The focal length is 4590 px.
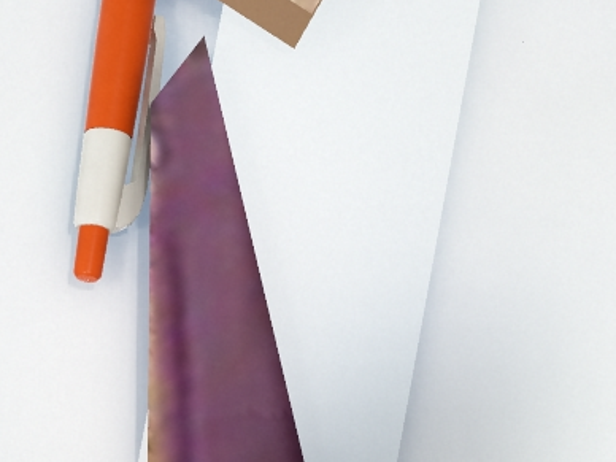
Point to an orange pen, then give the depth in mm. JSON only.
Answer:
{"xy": [103, 192], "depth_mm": 861}

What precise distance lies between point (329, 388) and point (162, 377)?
33 mm

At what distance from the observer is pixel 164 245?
857 mm

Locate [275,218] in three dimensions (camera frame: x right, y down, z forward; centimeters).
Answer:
(-0.6, -0.2, 87.0)

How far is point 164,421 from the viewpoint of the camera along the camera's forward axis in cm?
84.6

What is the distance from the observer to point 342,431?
0.857 m

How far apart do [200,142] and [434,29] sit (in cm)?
5.3

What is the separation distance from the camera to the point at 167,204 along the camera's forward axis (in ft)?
2.821

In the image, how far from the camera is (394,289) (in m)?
0.866

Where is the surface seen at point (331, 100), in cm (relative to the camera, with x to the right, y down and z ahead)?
(0.4, -2.5, 87.8)

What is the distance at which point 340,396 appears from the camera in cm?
85.9

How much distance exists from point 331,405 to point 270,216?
3.9 cm

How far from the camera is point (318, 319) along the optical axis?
2.834 feet

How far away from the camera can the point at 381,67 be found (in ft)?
2.889
